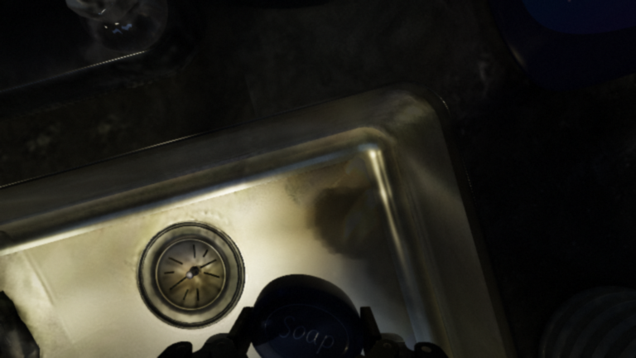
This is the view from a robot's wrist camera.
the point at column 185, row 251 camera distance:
314 millimetres.
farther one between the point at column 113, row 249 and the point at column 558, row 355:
The point at column 113, row 249.
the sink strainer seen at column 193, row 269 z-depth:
314 millimetres.
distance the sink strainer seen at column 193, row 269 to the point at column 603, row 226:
367 millimetres.
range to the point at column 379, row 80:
159 millimetres.
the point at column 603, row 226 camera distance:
162 millimetres.
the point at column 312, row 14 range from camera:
159 millimetres.
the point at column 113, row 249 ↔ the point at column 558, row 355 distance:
401 millimetres.
